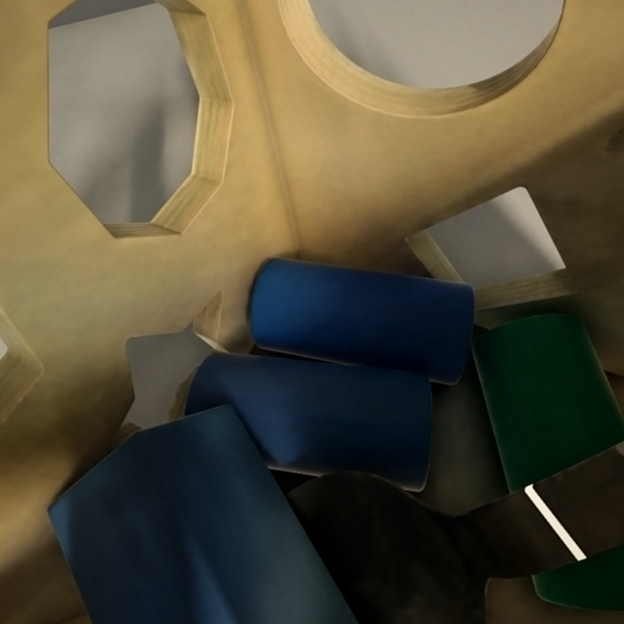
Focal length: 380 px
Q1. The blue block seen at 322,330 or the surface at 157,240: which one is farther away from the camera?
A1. blue block seen at 322,330

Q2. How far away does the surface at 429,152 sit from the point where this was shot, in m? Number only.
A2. 0.081

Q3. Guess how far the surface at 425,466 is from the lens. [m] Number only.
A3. 0.085

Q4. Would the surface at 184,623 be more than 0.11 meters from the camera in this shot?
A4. No.

